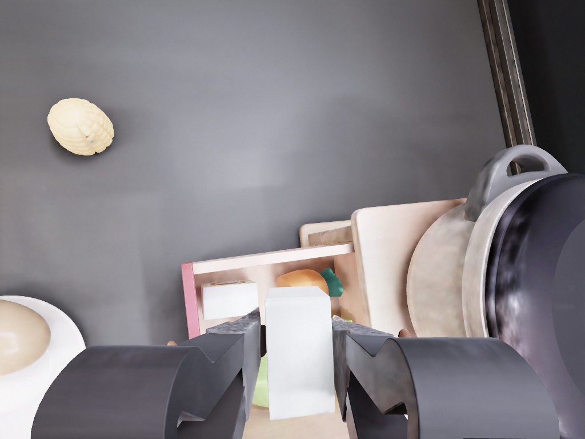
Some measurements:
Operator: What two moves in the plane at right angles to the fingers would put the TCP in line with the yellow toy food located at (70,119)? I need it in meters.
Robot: Just 0.144 m to the left and 0.105 m up.
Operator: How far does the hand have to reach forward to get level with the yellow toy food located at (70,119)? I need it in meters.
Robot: Close to 0.090 m.
